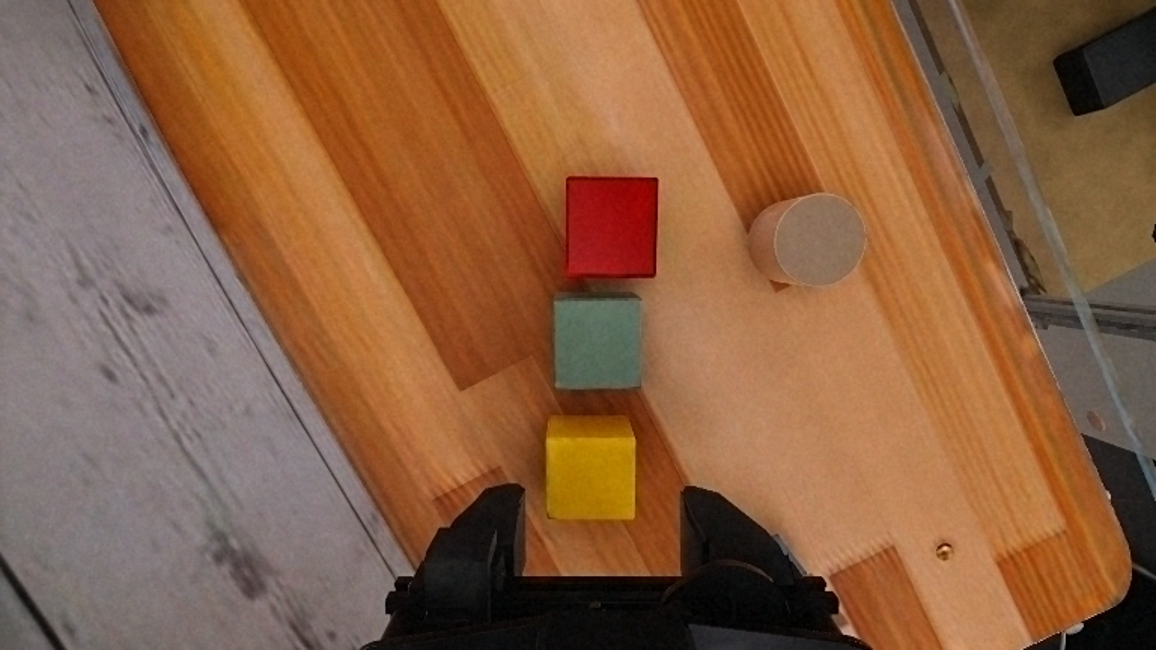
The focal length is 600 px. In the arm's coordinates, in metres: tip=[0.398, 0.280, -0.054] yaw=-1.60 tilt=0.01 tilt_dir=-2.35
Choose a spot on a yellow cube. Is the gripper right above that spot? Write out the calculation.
Yellow cube: pixel (599, 477)
Going straight down, the gripper lands at: (599, 495)
Gap right in the picture ≈ 0.000 m
Gap up in the picture ≈ 0.006 m
Picture right, in the arm's axes = (cos(yaw), sin(yaw)) = (cos(-1.60), sin(-1.60)) = (-0.029, -1.000)
Picture up, in the arm's axes = (-sin(yaw), cos(yaw)) = (1.000, -0.029)
Move = gap right · picture right + gap up · picture up = 0.000 · (-0.029, -1.000) + 0.006 · (1.000, -0.029) = (0.006, 0.000) m
Target = tip + move = (0.398, 0.280) + (0.006, 0.000) = (0.404, 0.280) m
Distance to move = √(0.006² + 0.000²) = 0.006 m
Lined up (within 0.02 m)? 0.006 < 0.02, so yes
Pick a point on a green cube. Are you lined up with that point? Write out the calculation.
Green cube: pixel (608, 351)
Going straight down, the gripper lands at: (599, 495)
Gap right in the picture ≈ 0.003 m
Gap up in the picture ≈ 0.048 m
Picture right, in the arm's axes = (cos(yaw), sin(yaw)) = (cos(-1.60), sin(-1.60)) = (-0.029, -1.000)
Picture up, in the arm's axes = (-sin(yaw), cos(yaw)) = (1.000, -0.029)
Move = gap right · picture right + gap up · picture up = 0.003 · (-0.029, -1.000) + 0.048 · (1.000, -0.029) = (0.048, -0.004) m
Target = tip + move = (0.398, 0.280) + (0.048, -0.004) = (0.446, 0.276) m
Distance to move = √(0.048² + (-0.004)²) = 0.048 m
Lined up (within 0.02 m)? 0.048 ≥ 0.02, so no
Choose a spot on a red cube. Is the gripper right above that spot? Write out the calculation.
Red cube: pixel (619, 241)
Going straight down, the gripper lands at: (599, 495)
Gap right in the picture ≈ 0.006 m
Gap up in the picture ≈ 0.083 m
Picture right, in the arm's axes = (cos(yaw), sin(yaw)) = (cos(-1.60), sin(-1.60)) = (-0.029, -1.000)
Picture up, in the arm's axes = (-sin(yaw), cos(yaw)) = (1.000, -0.029)
Move = gap right · picture right + gap up · picture up = 0.006 · (-0.029, -1.000) + 0.083 · (1.000, -0.029) = (0.083, -0.008) m
Target = tip + move = (0.398, 0.280) + (0.083, -0.008) = (0.481, 0.272) m
Distance to move = √(0.083² + (-0.008)²) = 0.083 m
Lined up (within 0.02 m)? 0.083 ≥ 0.02, so no
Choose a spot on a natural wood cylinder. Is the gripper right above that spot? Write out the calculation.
Natural wood cylinder: pixel (822, 226)
Going straight down, the gripper lands at: (599, 495)
Gap right in the picture ≈ 0.069 m
Gap up in the picture ≈ 0.087 m
Picture right, in the arm's axes = (cos(yaw), sin(yaw)) = (cos(-1.60), sin(-1.60)) = (-0.029, -1.000)
Picture up, in the arm's axes = (-sin(yaw), cos(yaw)) = (1.000, -0.029)
Move = gap right · picture right + gap up · picture up = 0.069 · (-0.029, -1.000) + 0.087 · (1.000, -0.029) = (0.085, -0.072) m
Target = tip + move = (0.398, 0.280) + (0.085, -0.072) = (0.483, 0.208) m
Distance to move = √(0.085² + (-0.072)²) = 0.111 m
Lined up (within 0.02 m)? 0.111 ≥ 0.02, so no
